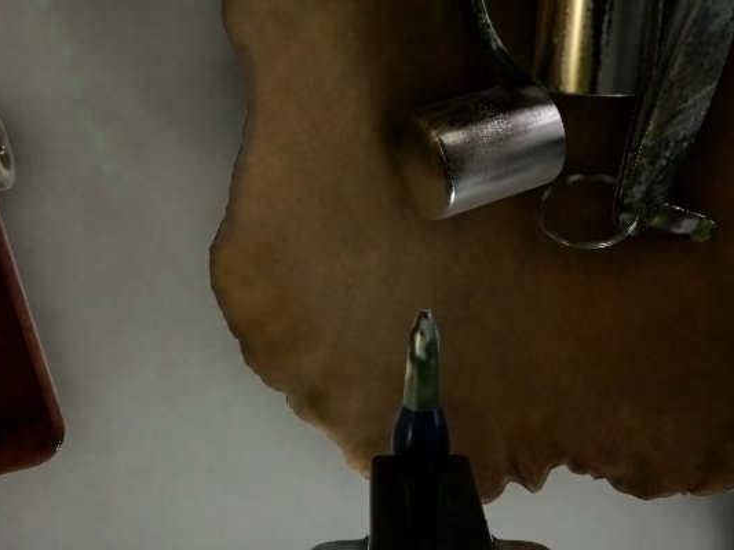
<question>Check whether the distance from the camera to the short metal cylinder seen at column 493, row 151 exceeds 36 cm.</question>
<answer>No.</answer>
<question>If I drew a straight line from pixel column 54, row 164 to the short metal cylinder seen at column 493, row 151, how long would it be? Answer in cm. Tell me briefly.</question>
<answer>Around 12.4 cm, point to point.</answer>
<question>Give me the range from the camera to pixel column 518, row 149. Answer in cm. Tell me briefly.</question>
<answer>The camera is 23.4 cm from pixel column 518, row 149.</answer>
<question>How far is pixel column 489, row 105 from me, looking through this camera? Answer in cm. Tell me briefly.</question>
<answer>23.5 cm, roughly.</answer>
